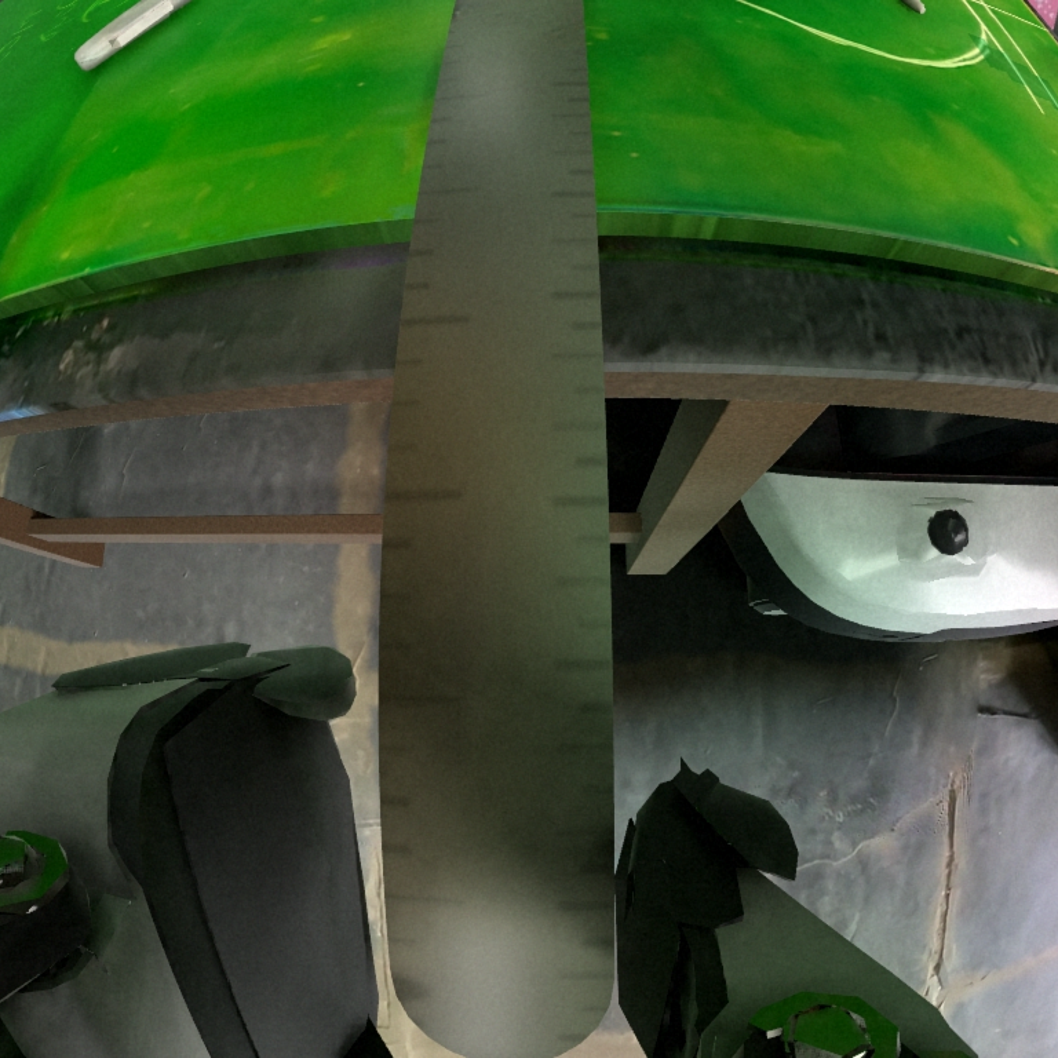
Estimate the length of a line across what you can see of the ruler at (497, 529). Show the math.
True span ~ 2.8 cm
Endpoints: (382, 529), (608, 529)
Span in the image = 608 - 382 = 226 px
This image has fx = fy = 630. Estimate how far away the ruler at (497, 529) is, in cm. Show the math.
Distance = focal length * true span / span in the image = 630 * 2.8 / 226 = 7.8 cm
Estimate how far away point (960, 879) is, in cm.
80.5
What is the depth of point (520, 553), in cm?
7.6
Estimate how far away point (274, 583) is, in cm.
92.4
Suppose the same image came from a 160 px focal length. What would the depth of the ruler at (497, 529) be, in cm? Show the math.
Distance = focal length * true span / span in the image = 160 * 2.8 / 226 = 2.0 cm
